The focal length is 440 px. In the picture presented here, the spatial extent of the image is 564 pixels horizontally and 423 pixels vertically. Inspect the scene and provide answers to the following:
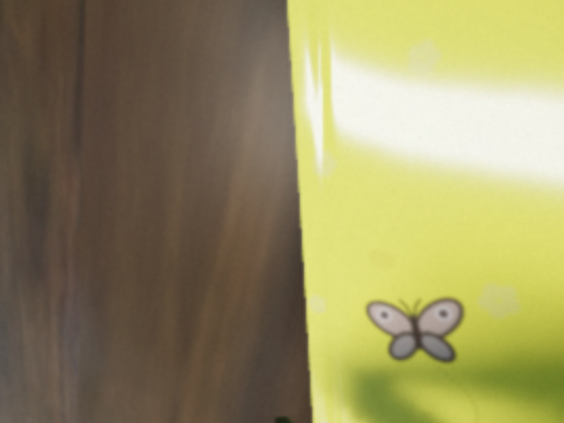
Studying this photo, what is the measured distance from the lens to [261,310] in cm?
14.8

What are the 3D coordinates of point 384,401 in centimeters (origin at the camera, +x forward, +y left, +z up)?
(12.1, -2.8, -5.4)

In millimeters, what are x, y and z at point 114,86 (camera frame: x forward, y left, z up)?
(162, 61, 43)

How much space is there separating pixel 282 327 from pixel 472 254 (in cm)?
6.8

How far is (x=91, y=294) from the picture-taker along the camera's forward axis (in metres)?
0.20

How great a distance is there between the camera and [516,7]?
3.51 inches

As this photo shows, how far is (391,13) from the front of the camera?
0.329 ft

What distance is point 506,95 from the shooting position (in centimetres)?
9.3

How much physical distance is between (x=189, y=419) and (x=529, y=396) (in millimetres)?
137

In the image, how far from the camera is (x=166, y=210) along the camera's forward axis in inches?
6.37

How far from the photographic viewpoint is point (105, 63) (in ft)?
0.53

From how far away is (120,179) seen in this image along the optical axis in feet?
0.56

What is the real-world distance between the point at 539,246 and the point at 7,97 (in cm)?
21.6

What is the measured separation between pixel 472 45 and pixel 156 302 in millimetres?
142

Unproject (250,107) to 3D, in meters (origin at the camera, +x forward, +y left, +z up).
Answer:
(0.133, 0.010, 0.029)

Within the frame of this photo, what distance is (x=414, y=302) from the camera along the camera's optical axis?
111 millimetres
